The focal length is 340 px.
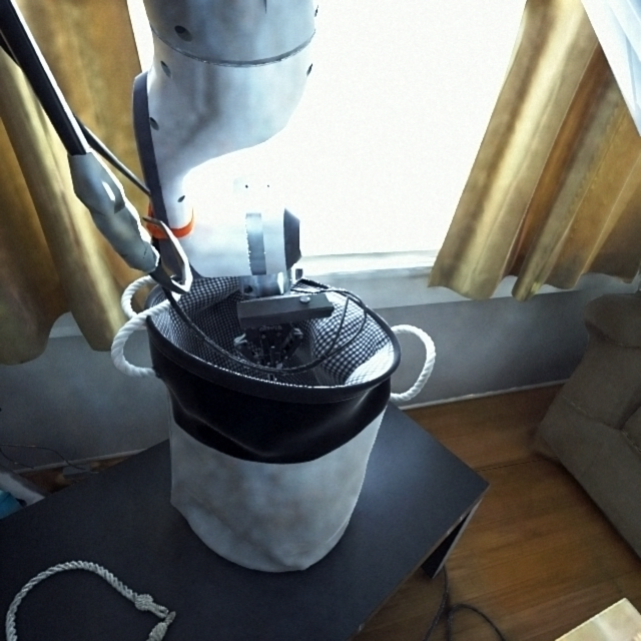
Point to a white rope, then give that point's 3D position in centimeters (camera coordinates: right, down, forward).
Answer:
(143, 602), at (-29.3, 46.7, 56.9)

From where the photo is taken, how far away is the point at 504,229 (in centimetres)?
84.9

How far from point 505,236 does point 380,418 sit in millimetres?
622

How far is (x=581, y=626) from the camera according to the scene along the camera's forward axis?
0.365 metres

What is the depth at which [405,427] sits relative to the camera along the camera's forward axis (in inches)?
36.33

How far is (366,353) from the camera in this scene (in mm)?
558

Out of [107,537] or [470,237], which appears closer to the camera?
[107,537]

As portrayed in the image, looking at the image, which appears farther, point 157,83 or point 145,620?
point 145,620

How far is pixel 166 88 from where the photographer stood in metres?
0.234

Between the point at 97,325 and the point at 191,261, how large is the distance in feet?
1.227

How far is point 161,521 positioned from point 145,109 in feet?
2.411

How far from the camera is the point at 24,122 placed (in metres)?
0.473

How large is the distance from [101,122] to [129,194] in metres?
0.132

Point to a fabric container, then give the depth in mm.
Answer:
[277, 462], 422 mm

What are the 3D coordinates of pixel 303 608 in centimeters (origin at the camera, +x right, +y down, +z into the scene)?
(-2.8, 49.3, 58.9)

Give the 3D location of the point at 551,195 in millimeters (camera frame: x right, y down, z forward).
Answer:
(643, -347, 958)

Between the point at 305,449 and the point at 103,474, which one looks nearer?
the point at 305,449

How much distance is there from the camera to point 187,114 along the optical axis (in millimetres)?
241

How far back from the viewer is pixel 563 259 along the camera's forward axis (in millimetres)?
1029
